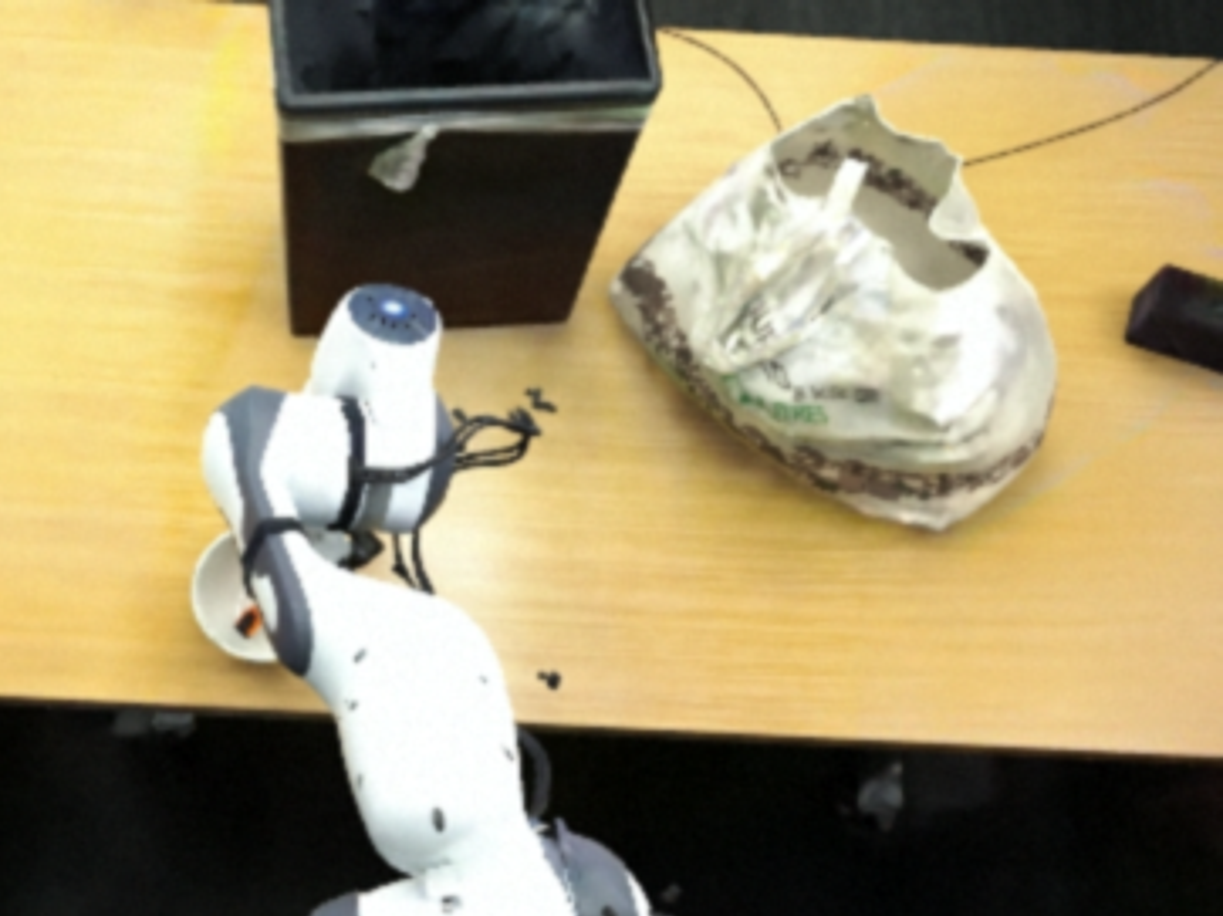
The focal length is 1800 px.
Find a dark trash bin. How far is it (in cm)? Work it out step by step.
Location: (508, 261)
Edge pixels: (284, 237), (604, 223)
Size in pixels = √((604 − 284)² + (237 − 223)²) = 320 px
Actual size ≈ 28.4 cm
Distance from the camera = focal length × actual size ÷ size in pixels = 1800 × 28.4 ÷ 320 = 159.8 cm
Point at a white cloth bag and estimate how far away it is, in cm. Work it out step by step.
Location: (873, 403)
Edge pixels: (723, 174), (1019, 470)
Size in pixels = √((1019 − 723)² + (470 − 174)²) = 419 px
Actual size ≈ 39.1 cm
Distance from the camera = focal length × actual size ÷ size in pixels = 1800 × 39.1 ÷ 419 = 168.0 cm
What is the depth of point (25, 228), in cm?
179.1
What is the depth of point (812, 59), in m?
1.890
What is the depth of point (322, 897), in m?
2.312
